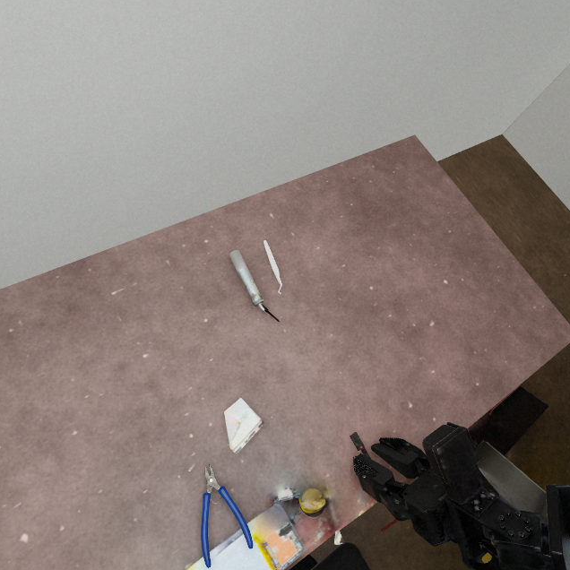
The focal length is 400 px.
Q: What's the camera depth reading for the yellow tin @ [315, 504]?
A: 596 millimetres
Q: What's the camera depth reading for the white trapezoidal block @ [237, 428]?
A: 620 millimetres
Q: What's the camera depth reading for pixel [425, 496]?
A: 499 millimetres
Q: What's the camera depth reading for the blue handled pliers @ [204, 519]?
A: 554 millimetres
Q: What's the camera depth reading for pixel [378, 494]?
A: 556 millimetres
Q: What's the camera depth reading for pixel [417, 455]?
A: 585 millimetres
